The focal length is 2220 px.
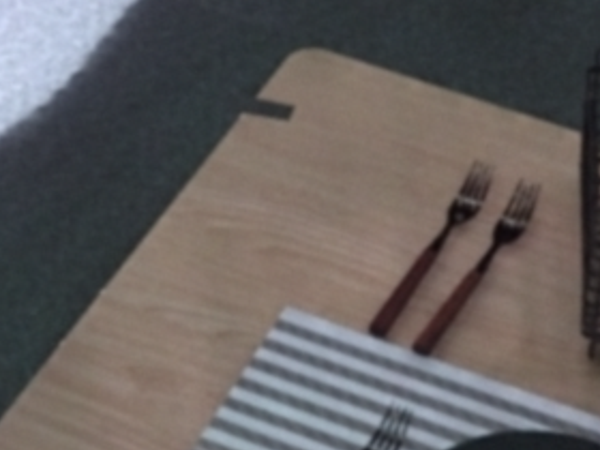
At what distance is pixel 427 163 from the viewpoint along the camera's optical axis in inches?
74.85

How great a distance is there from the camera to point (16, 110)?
287.4 centimetres

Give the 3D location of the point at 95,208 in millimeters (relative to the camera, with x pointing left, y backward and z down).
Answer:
(252, -2742, -20)

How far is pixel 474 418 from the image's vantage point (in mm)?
1694

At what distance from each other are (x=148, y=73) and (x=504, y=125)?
1064mm

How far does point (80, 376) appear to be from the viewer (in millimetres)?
1733

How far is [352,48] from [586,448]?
1.387 m

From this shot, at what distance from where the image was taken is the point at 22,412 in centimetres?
170.7

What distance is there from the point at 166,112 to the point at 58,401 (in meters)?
1.189

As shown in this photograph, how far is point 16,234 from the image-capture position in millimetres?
2711

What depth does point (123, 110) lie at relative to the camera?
2873 mm

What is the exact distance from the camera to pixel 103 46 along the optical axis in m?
2.966

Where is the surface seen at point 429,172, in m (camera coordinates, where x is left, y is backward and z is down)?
(-0.110, -1.894, -0.045)
